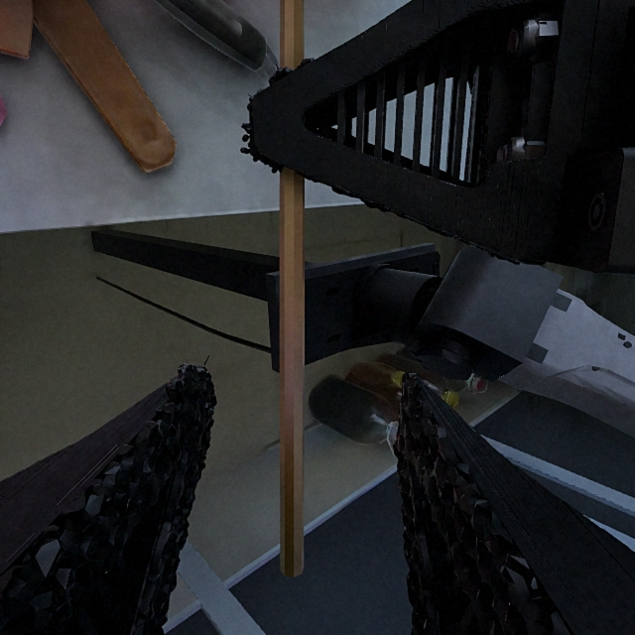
What's the range from the camera to the chopstick @ (x=295, y=388)?
13.1 centimetres
What's the range from the camera to the wooden spatula @ (x=95, y=76)?
22.6 centimetres
What's the range from the camera to the spot at pixel (x=454, y=150)?
10.4 centimetres
What's the range from the camera to the spot at pixel (x=593, y=440)?
144.1 centimetres
What's the range from the camera to the spot at pixel (x=238, y=454)?
133.1 centimetres
